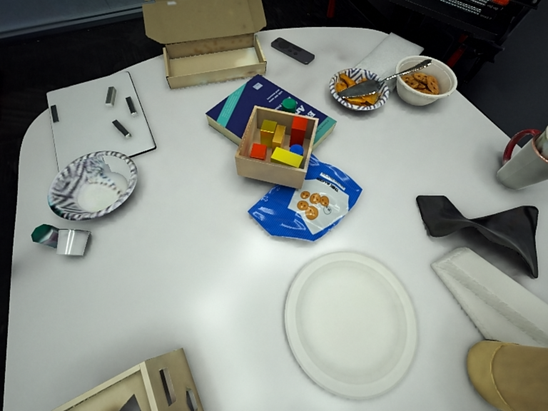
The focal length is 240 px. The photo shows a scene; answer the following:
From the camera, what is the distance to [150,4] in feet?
2.10

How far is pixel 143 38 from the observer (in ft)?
6.38

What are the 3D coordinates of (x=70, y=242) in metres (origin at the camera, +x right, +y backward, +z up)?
(-0.353, -0.420, -0.065)

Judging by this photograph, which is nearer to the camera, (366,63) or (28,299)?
(28,299)

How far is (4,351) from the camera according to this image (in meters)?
1.02

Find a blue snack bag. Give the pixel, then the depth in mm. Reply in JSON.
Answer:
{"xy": [305, 218], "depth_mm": 467}

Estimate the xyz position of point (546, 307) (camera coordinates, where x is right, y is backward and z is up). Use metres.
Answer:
(0.456, -0.404, -0.170)

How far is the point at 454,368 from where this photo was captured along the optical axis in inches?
15.40

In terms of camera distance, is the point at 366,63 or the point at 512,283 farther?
the point at 366,63

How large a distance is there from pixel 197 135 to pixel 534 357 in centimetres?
68.3

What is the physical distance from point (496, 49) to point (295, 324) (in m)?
0.96

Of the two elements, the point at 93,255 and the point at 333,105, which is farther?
the point at 333,105

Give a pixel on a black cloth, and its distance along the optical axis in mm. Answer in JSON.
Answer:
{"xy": [511, 235], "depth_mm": 464}

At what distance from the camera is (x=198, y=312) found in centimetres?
41.5

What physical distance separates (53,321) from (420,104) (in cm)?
90.4

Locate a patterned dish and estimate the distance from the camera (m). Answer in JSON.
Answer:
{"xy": [85, 192], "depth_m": 0.502}

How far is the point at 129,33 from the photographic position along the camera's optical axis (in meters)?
1.97

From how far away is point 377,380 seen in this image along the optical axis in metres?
0.37

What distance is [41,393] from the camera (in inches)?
14.22

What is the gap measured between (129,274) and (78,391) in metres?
0.17

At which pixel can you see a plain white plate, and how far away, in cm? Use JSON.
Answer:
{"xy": [342, 352], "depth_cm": 39.4}
